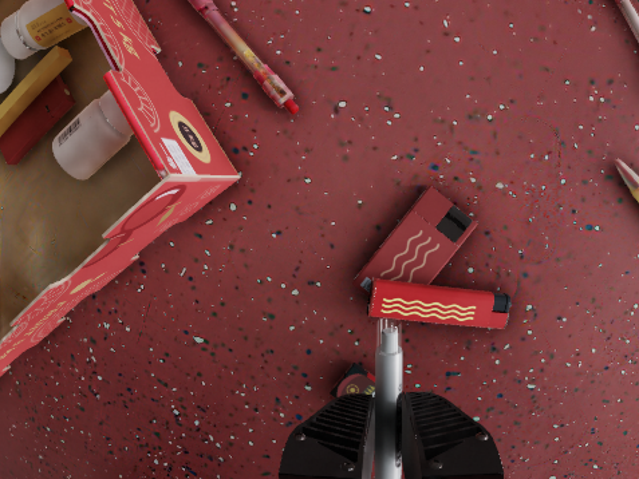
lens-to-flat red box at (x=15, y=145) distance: 31 cm
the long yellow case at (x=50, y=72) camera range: 29 cm
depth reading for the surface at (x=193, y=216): 30 cm
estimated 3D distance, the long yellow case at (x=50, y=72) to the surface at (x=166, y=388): 22 cm
